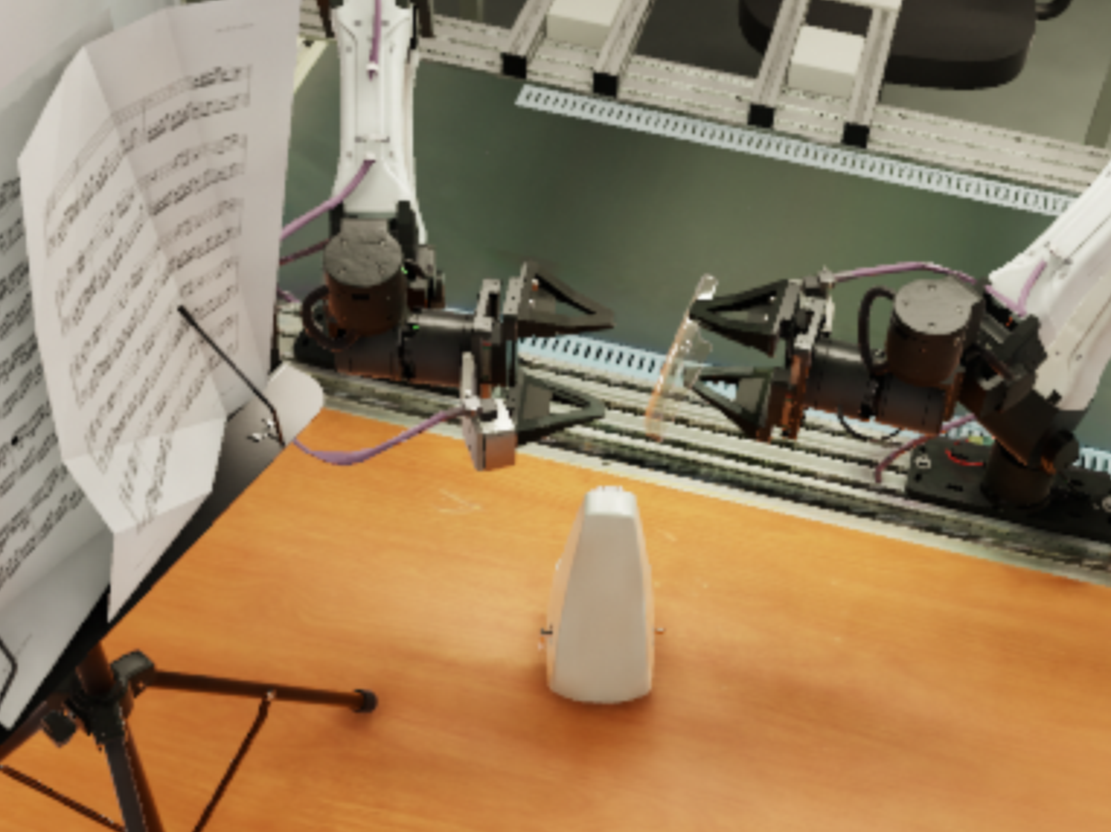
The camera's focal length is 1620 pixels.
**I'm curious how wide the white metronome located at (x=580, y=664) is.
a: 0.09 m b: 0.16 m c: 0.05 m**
a

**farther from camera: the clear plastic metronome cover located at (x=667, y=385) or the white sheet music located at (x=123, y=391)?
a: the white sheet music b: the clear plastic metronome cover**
b

